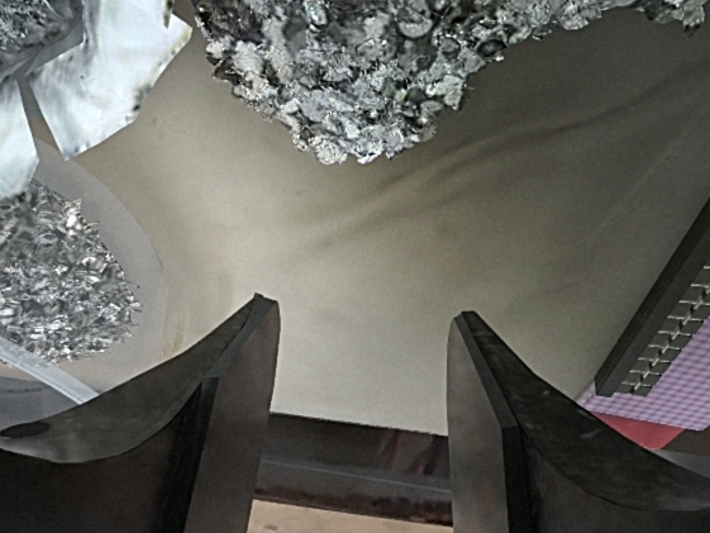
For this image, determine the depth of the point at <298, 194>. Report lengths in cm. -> around 19.6 cm
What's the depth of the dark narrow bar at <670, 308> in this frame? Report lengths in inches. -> around 8.1 in
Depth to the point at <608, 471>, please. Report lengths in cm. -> around 7.2 cm
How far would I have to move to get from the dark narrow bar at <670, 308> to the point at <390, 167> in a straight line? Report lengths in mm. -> around 93 mm
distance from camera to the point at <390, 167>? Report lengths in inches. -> around 7.3 in
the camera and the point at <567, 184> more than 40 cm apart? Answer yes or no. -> no
